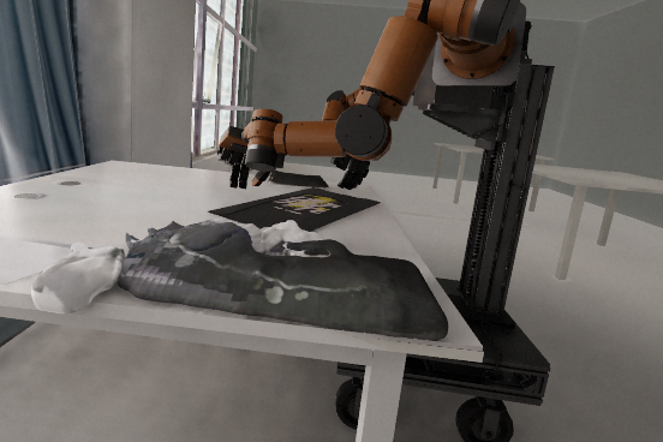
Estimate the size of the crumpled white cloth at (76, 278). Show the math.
Physical span ≈ 14.8 cm
Endpoints: (42, 310), (113, 246)
Span in the image = √((113 - 42)² + (310 - 246)²) = 96 px
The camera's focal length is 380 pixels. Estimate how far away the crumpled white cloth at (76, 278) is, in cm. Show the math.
Distance = focal length × physical span / span in the image = 380 × 14.8 / 96 = 58.6 cm
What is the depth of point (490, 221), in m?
1.221
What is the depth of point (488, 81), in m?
0.945
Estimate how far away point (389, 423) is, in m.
0.605
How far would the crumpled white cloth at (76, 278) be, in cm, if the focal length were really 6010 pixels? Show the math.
Distance = focal length × physical span / span in the image = 6010 × 14.8 / 96 = 926.5 cm
